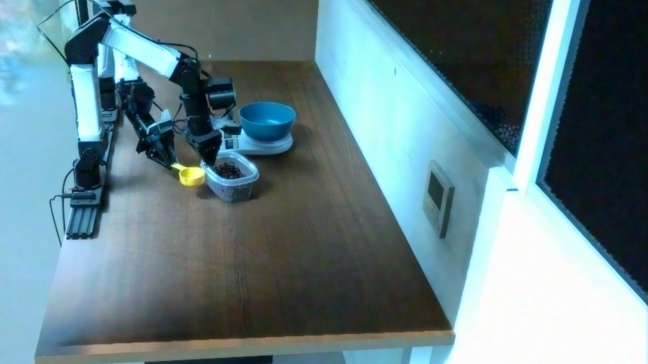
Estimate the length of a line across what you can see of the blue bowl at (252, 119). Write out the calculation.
Physical span: about 15.5 cm
Opposite edges: (240, 121), (294, 121)
Apparent span = 294 - 240 = 54 px
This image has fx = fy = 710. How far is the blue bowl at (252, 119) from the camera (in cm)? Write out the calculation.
Distance from the camera = focal length * physical span / apparent span = 710 * 15.5 / 54 = 203.8 cm
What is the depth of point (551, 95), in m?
1.073
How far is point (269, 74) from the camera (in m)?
2.661
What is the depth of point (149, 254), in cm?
159.8
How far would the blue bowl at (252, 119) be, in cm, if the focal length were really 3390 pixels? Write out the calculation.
Distance from the camera = focal length * physical span / apparent span = 3390 * 15.5 / 54 = 973.1 cm
